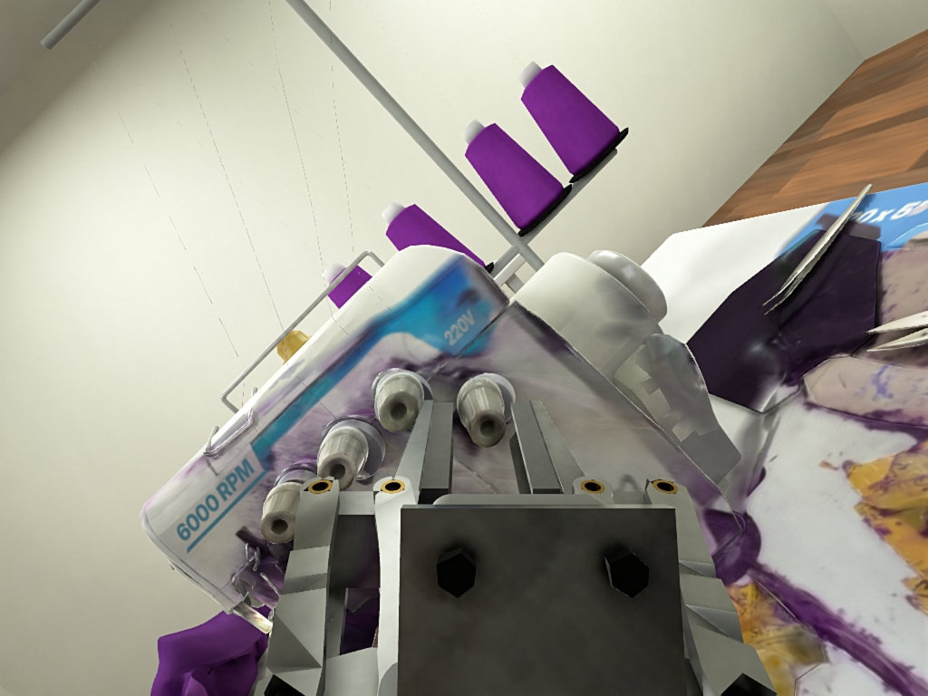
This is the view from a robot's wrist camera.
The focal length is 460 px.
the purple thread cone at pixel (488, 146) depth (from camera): 0.497 m
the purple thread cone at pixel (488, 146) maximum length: 0.128 m
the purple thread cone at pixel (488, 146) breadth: 0.056 m
